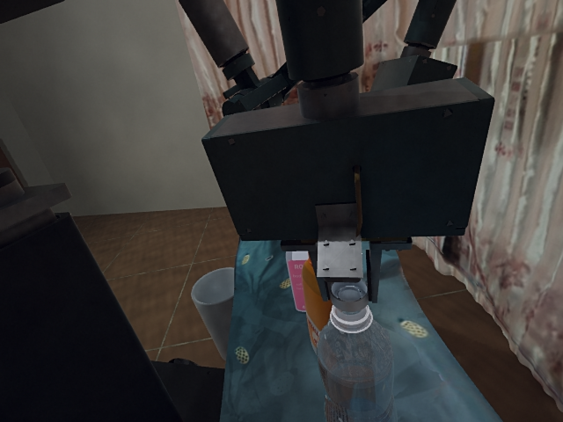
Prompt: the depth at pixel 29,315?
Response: 24.1 cm.

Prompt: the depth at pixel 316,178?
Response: 16.8 cm.

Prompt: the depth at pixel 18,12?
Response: 28.6 cm.

